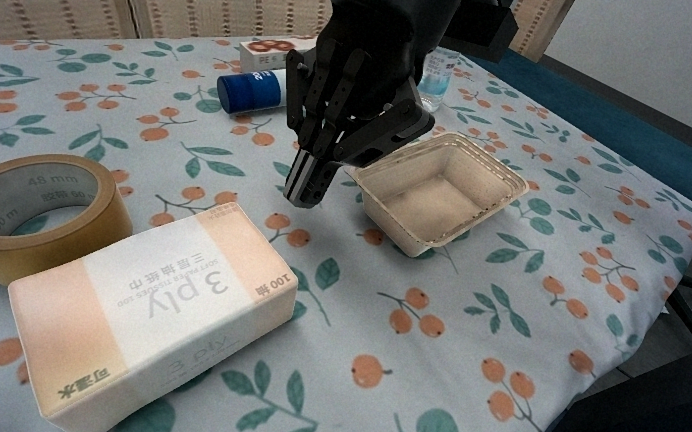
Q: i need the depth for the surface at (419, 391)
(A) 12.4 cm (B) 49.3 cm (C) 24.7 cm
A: C
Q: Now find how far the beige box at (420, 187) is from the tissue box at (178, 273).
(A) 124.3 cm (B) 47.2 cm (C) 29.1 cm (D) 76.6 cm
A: C
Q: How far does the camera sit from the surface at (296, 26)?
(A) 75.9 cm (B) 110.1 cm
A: A
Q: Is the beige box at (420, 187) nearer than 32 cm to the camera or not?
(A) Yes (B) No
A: B
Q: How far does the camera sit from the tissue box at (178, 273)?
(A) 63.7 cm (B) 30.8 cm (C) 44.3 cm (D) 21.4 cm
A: D
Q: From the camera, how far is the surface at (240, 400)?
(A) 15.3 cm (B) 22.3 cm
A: B
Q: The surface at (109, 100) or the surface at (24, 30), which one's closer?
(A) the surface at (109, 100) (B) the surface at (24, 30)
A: A
